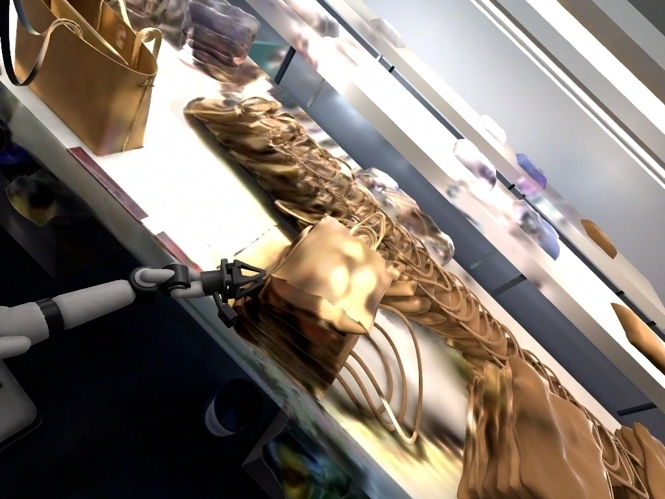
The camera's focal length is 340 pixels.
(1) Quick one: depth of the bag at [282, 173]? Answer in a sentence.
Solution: The depth of the bag at [282, 173] is 4.0 feet.
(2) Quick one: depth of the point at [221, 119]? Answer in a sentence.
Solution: The depth of the point at [221, 119] is 4.1 feet.
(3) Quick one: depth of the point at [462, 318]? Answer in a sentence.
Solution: The depth of the point at [462, 318] is 4.0 feet.
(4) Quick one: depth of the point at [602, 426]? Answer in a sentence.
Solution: The depth of the point at [602, 426] is 4.4 feet.
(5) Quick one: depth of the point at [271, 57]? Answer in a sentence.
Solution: The depth of the point at [271, 57] is 7.2 feet.
